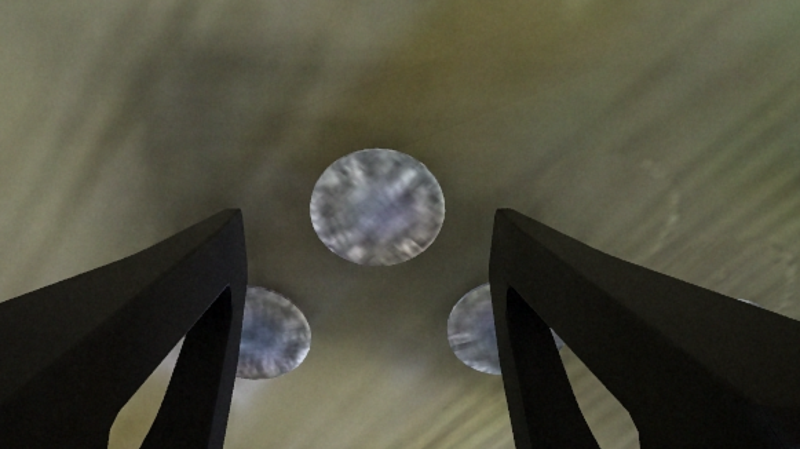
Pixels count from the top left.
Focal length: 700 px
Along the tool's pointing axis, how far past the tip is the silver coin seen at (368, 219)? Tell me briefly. Approximately 10 mm.
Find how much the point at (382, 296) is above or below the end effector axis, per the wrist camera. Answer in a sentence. Moving 22 mm down aligns it.
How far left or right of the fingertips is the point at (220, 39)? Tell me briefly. 25 mm left or so.
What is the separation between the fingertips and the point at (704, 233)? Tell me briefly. Something like 66 mm.
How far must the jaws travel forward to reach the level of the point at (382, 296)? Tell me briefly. 12 mm along the approach axis.
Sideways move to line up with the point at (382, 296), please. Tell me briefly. 3 mm right to line up with the point at (382, 296).
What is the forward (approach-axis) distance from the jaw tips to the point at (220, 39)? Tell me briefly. Approximately 12 mm.
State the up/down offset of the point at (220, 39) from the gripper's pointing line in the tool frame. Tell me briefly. Target offset 32 mm up.
